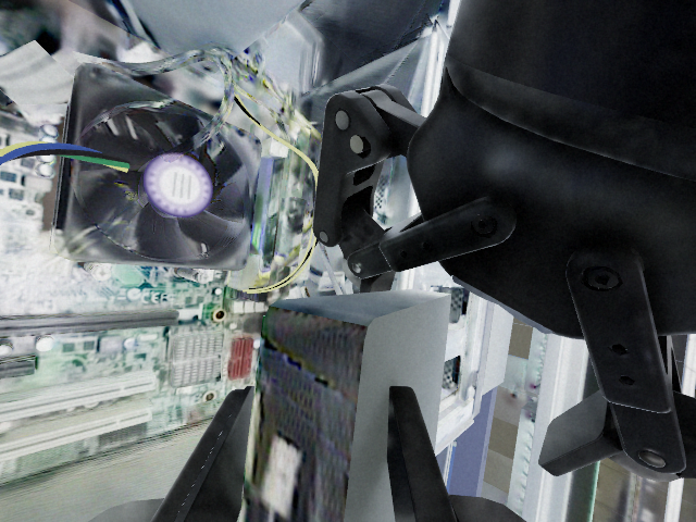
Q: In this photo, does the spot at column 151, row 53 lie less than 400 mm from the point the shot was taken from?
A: Yes
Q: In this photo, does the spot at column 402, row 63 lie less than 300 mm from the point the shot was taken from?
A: Yes
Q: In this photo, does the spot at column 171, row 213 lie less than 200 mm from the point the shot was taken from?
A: Yes
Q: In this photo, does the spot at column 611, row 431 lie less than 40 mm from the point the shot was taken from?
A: No
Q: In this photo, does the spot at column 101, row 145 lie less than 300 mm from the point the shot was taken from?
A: Yes
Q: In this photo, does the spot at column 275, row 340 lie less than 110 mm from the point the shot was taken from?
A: Yes
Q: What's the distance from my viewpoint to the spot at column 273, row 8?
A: 142 mm
